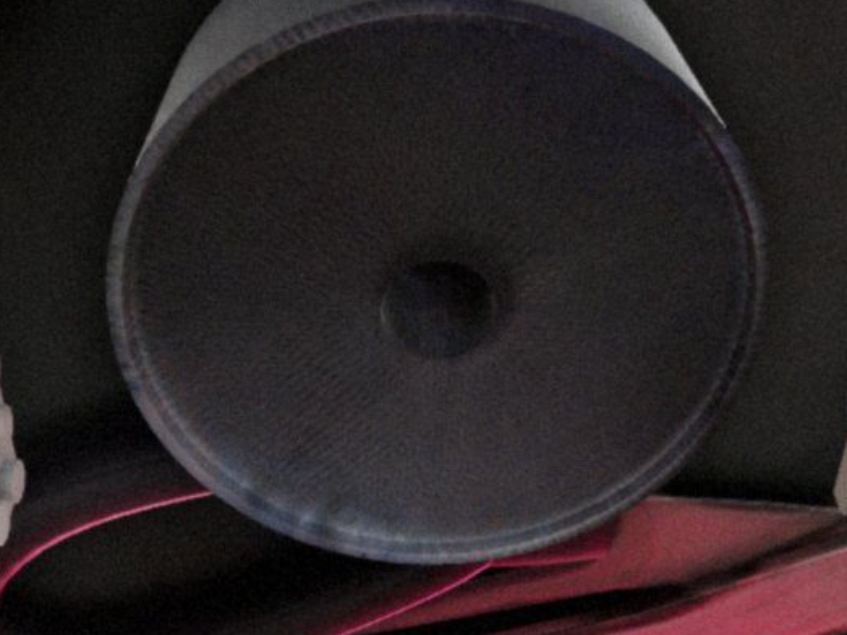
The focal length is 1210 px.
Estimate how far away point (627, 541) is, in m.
0.13
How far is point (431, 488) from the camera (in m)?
0.10
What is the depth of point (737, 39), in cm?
10.7
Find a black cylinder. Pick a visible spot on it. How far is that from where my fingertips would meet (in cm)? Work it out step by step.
Where the fingertips would meet: pixel (434, 345), depth ≈ 8.9 cm
Black cylinder: pixel (481, 214), depth ≈ 9.0 cm
Forward = object depth - fingertip depth = 9.0 - 8.9 = 0.1 cm
Right of the fingertips ≈ 0.4 cm
Down from the fingertips ≈ -1.0 cm
Straight-line distance = √(forward² + right² + down²) = √(0.1² + 0.4² + (-1.0)²) = 1.1 cm
